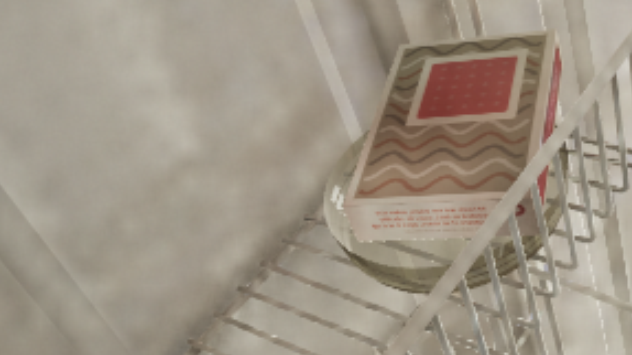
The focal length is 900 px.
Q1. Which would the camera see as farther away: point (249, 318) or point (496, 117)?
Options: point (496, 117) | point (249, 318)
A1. point (249, 318)

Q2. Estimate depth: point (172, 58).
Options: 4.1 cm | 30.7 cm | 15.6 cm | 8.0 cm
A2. 30.7 cm

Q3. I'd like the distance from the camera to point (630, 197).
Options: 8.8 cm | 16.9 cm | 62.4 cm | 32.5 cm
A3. 62.4 cm

